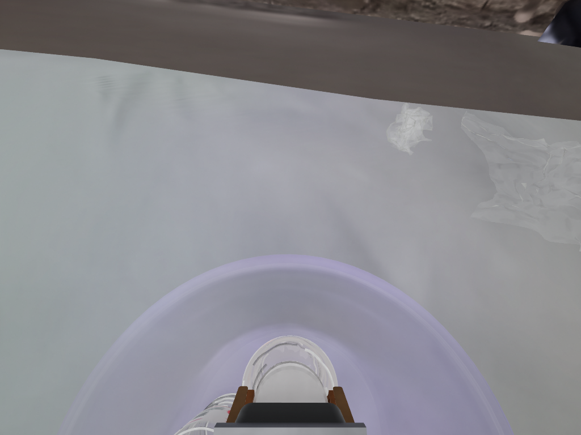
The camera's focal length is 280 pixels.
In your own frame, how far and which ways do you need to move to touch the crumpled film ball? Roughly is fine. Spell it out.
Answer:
right by seventeen centimetres; up by sixteen centimetres; forward by thirty centimetres
